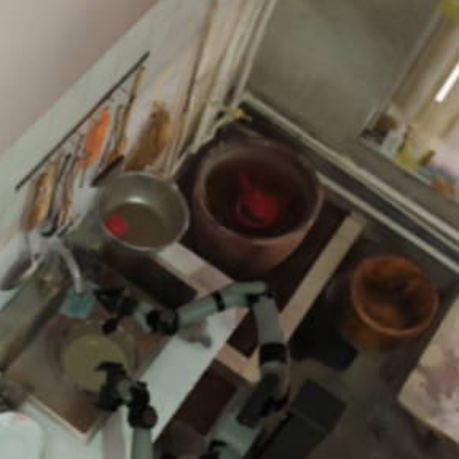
(1) In the real world, how wide is the orange-brown round container seen at x=392, y=286?
Solution: 0.41m
(2) Which is the more faraway one, the blue sponge seen at x=69, y=305 or the red scoop seen at x=260, y=198?
Solution: the red scoop
(3) How far is the orange-brown round container seen at x=392, y=286 from where the picture was taken?
Solution: 4.60m
